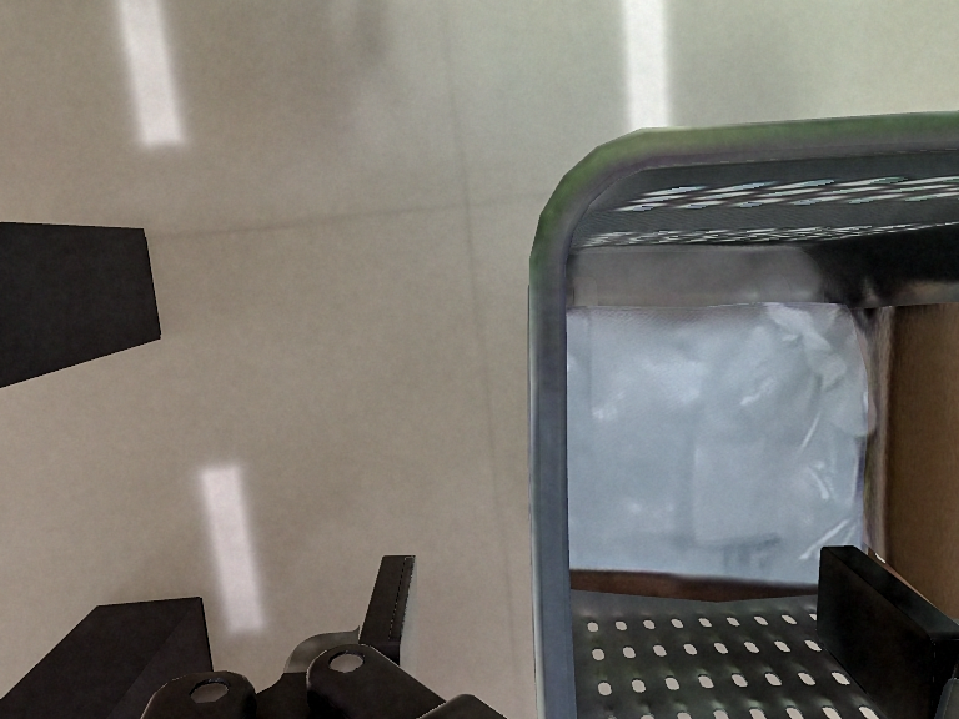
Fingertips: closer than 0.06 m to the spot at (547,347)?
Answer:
No.
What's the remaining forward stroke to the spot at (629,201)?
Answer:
Roughly 0.193 m.
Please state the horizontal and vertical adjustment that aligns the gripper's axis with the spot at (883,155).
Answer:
Right: 0.108 m / up: 0.103 m.
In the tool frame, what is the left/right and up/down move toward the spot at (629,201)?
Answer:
Right: 0.045 m / up: 0.094 m.
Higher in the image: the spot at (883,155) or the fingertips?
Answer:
The spot at (883,155).
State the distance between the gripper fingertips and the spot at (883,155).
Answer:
Roughly 0.175 m.
